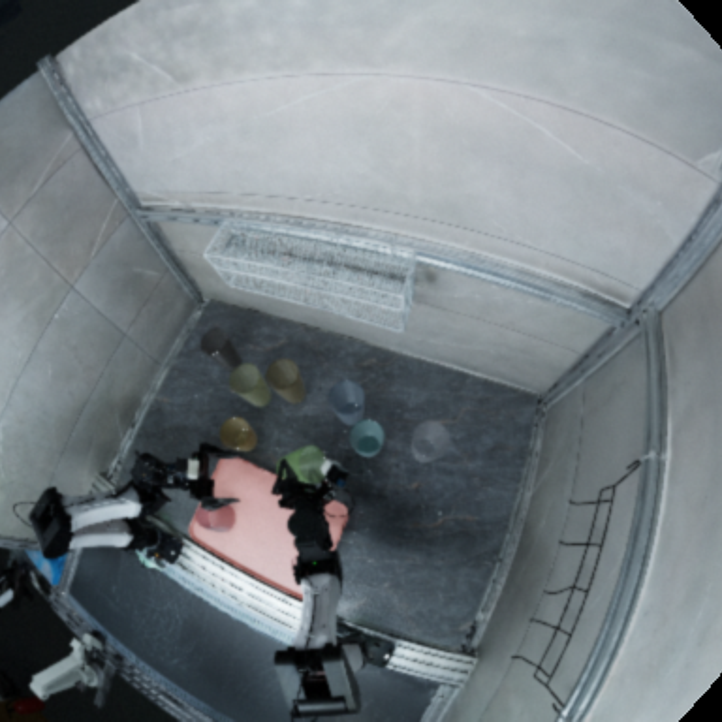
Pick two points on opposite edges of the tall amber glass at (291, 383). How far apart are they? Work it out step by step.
Physical size: about 12.2 cm
Opposite edges: (271, 363), (304, 395)
Apparent size = sqrt((304 - 271)^2 + (395 - 363)^2) = 46 px
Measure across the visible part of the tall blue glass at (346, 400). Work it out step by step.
Physical size: about 10.9 cm
Opposite edges: (346, 379), (346, 424)
Apparent size = 424 - 379 = 45 px
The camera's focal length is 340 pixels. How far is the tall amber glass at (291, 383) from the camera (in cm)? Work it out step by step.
Distance = focal length * physical size / apparent size = 340 * 12.2 / 46 = 90.2 cm
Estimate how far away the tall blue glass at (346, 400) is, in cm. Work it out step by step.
Distance = focal length * physical size / apparent size = 340 * 10.9 / 45 = 82.4 cm
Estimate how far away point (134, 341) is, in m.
0.975
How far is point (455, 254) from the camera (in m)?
0.568
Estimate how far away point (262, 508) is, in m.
0.823
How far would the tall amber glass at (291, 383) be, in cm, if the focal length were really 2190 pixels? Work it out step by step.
Distance = focal length * physical size / apparent size = 2190 * 12.2 / 46 = 580.8 cm
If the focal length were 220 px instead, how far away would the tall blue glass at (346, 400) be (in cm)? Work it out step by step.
Distance = focal length * physical size / apparent size = 220 * 10.9 / 45 = 53.3 cm
